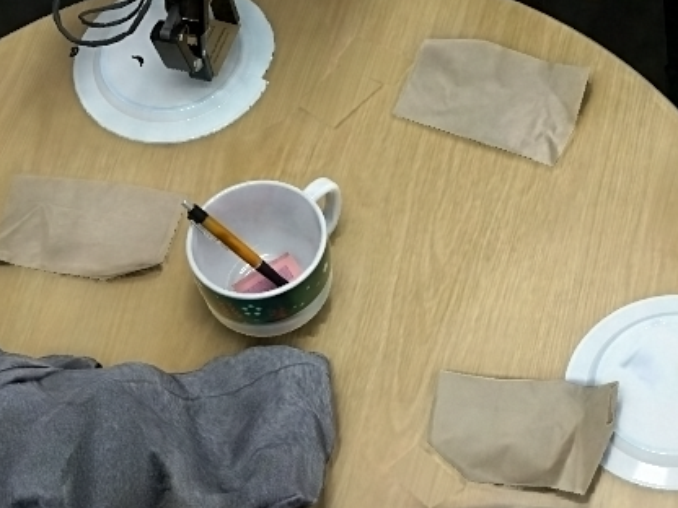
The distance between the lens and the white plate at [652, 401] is 7.5 ft.
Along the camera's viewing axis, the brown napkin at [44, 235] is 8.1 ft out.
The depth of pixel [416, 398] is 7.7 ft.
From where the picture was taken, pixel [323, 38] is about 8.4 ft away.
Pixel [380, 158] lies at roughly 8.1 ft from the camera.
